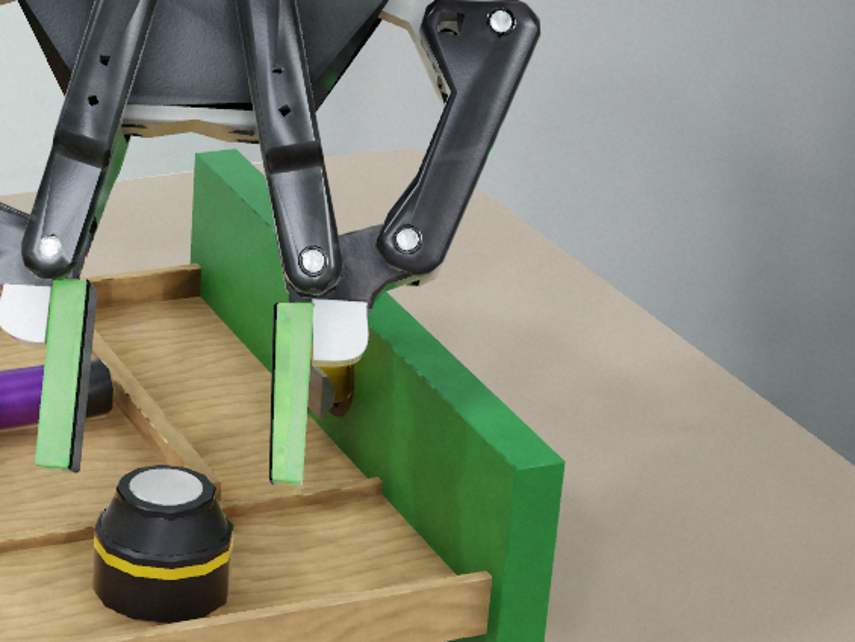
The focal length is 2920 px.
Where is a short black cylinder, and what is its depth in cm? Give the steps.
Pixel: (177, 544)
Edges: (158, 623), (167, 465)
Apparent size = √((167 − 158)² + (623 − 465)²) = 158 px
True size ≈ 3.3 cm
Depth = focal length × true size / apparent size = 2920 × 3.3 / 158 = 61.0 cm
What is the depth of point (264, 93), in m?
0.579
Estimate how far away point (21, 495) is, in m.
0.644
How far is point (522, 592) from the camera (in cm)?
60.4
